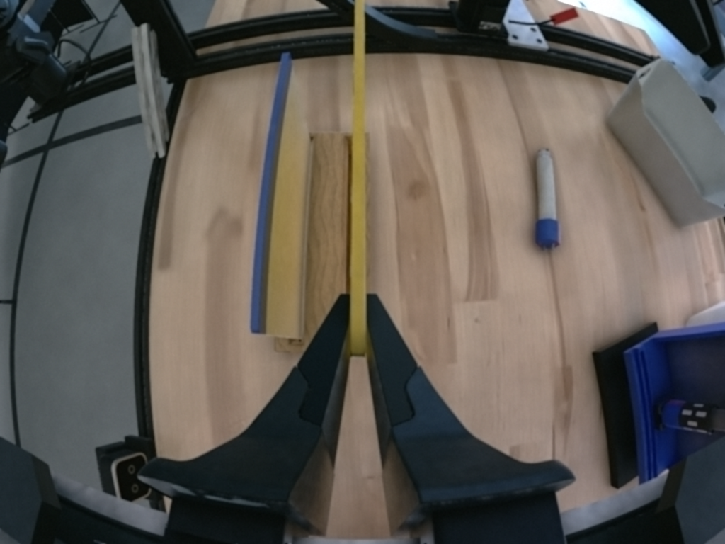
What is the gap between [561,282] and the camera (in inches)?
10.98

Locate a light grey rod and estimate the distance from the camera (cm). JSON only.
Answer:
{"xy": [545, 185], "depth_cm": 28.1}

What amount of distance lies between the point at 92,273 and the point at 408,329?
150.7 centimetres

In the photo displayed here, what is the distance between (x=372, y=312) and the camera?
9.9 centimetres

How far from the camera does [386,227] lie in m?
0.289

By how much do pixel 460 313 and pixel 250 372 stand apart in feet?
0.589

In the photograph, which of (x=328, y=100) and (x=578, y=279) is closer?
(x=578, y=279)

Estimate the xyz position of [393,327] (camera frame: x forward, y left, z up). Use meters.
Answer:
(0.093, -0.008, -0.015)

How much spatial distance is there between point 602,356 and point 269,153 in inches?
12.13

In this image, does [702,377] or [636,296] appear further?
[636,296]

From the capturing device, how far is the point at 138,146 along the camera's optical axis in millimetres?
1298

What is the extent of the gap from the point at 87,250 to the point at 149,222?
1.357 metres

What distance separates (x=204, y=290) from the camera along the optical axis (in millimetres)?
277

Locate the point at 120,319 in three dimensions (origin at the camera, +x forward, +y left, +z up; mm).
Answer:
(1131, 969, -191)

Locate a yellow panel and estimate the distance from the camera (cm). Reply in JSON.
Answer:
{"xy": [360, 346], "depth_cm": 9.2}

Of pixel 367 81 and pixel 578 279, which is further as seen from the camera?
pixel 367 81

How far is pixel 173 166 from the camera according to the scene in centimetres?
30.3

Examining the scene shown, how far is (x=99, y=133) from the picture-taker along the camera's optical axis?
1324 mm

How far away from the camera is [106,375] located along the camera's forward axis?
1.082m

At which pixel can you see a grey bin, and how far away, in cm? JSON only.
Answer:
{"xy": [689, 159], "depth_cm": 30.3}
